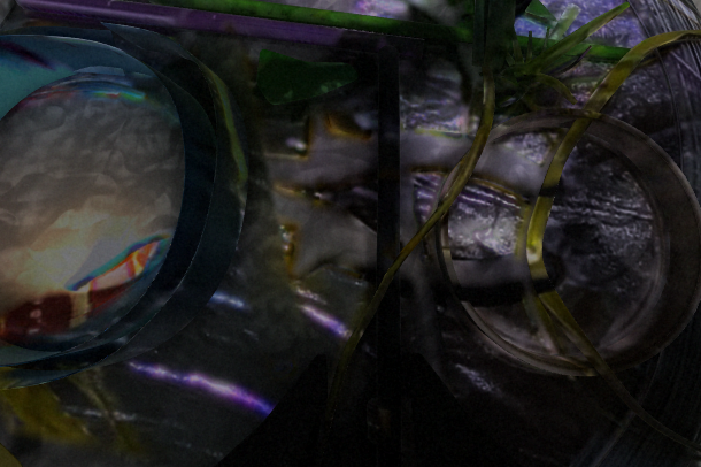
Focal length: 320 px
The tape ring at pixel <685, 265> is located 10.8 centimeters from the end effector's fingertips.
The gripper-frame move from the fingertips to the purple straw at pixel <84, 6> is 10.5 centimeters left, 11.5 centimeters up and 5.4 centimeters forward.
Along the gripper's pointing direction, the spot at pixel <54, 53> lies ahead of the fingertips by 3.6 centimeters.
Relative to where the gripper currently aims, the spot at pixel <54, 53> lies 10.4 centimeters left and 9.7 centimeters up.
